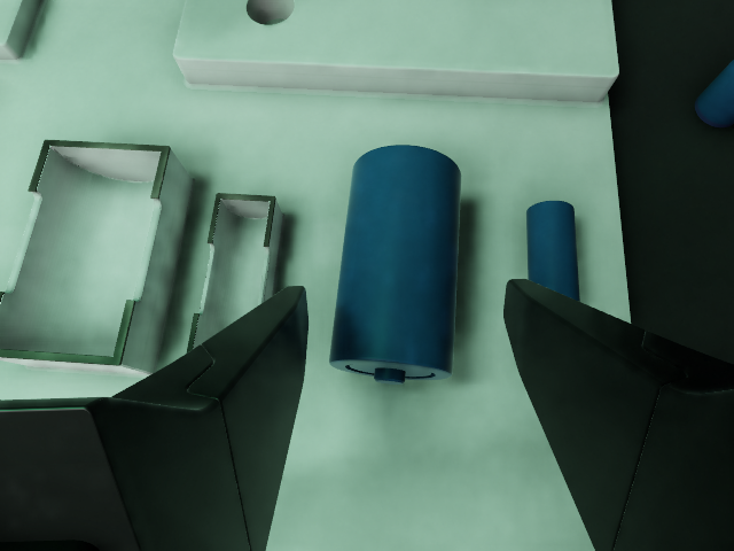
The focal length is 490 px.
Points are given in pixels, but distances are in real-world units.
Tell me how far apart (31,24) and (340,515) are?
8.21 inches

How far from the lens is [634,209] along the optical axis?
166mm

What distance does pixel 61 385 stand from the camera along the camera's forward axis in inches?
5.70

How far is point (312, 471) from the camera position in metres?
0.14

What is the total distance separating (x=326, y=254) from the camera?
156 millimetres

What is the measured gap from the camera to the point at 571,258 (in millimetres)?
140

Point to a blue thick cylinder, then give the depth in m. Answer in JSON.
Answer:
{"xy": [385, 199], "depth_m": 0.127}

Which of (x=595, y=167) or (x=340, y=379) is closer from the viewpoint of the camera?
(x=340, y=379)

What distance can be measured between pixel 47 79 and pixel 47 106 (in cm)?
1.2

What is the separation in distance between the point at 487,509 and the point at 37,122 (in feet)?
0.64

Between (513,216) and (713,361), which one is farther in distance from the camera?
(513,216)

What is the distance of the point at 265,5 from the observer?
7.09 inches

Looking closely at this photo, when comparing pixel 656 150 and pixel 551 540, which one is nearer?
pixel 551 540

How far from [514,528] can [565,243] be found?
8.0 centimetres

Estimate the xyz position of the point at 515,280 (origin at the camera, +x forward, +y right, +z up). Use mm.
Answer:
(107, 33, -1)

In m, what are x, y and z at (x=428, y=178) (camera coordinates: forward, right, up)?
(0.128, 0.016, 0.026)

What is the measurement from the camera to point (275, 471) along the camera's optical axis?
0.279 feet

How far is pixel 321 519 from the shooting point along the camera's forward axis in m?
0.13
